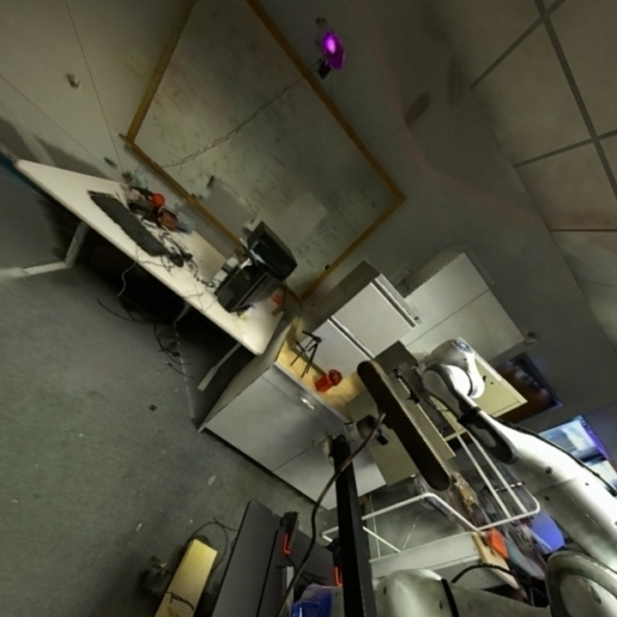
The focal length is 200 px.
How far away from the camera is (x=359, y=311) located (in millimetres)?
1065

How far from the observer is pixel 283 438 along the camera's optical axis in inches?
50.51

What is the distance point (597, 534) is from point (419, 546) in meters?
1.78

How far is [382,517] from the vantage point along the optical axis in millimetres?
1747

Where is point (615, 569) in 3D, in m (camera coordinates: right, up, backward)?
(0.501, -0.425, -0.288)

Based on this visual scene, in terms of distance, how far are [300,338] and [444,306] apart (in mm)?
1189

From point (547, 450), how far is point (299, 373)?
35.79 inches

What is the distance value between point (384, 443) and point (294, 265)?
3.410 feet

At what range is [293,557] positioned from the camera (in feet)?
2.09

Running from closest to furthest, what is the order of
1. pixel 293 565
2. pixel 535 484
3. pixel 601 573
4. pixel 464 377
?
pixel 601 573
pixel 535 484
pixel 464 377
pixel 293 565

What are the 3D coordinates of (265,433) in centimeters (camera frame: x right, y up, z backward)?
(-27.7, -83.5, -128.4)

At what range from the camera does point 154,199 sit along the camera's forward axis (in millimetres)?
1466

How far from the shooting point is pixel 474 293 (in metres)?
1.47

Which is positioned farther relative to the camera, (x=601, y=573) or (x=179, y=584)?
(x=179, y=584)

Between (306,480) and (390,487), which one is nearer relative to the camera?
(306,480)

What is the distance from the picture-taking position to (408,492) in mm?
1738

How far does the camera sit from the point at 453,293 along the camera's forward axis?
1486 mm
